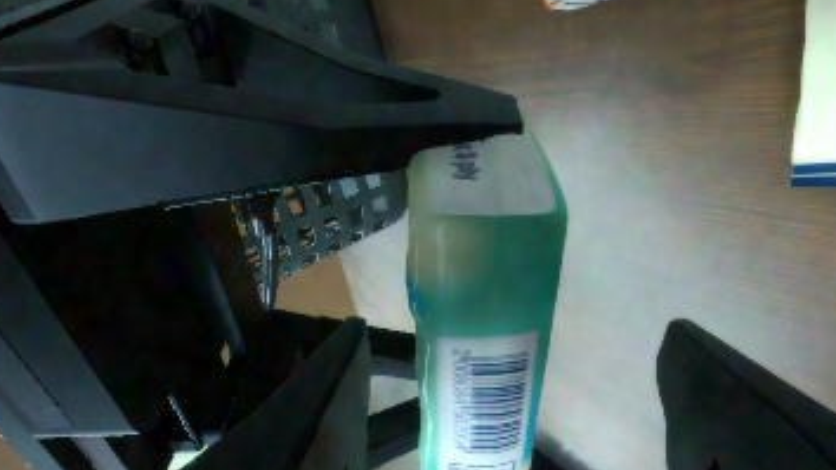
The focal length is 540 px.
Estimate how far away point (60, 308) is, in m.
0.09
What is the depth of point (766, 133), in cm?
20.9
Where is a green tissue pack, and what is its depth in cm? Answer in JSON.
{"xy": [516, 239], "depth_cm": 7.8}
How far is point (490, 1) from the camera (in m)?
0.32
